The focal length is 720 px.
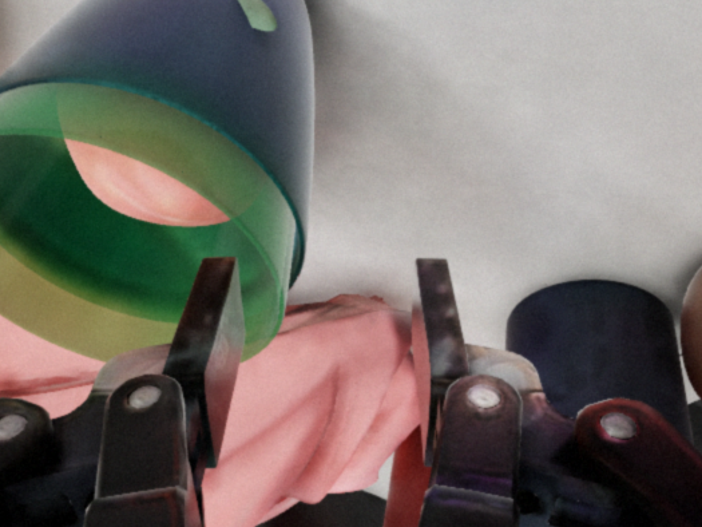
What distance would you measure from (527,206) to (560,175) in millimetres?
18

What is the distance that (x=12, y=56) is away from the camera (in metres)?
0.235

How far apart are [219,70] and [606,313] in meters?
0.184

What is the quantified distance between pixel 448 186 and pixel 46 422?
6.95 inches

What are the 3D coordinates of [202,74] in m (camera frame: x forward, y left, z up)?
(0.143, 0.029, 0.037)

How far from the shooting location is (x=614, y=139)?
228 millimetres

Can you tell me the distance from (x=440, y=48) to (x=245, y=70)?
79 mm

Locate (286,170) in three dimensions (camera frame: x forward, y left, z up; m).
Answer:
(0.151, 0.013, 0.019)

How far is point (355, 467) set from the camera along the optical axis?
0.331 metres

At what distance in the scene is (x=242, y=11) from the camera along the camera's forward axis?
0.540 ft

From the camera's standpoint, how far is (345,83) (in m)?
0.225

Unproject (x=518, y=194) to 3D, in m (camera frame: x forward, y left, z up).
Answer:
(0.253, -0.059, 0.024)

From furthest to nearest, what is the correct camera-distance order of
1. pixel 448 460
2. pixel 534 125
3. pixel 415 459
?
pixel 415 459
pixel 534 125
pixel 448 460

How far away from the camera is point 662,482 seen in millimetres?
94

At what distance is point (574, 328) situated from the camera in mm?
270

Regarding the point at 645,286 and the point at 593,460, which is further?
the point at 645,286

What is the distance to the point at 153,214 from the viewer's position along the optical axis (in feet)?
0.541

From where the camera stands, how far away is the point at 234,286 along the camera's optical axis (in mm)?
144

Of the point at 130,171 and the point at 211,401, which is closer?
the point at 211,401

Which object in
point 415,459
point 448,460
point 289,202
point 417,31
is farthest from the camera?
point 415,459

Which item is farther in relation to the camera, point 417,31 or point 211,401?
point 417,31

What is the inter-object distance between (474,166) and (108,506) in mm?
185

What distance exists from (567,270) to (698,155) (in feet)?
0.230
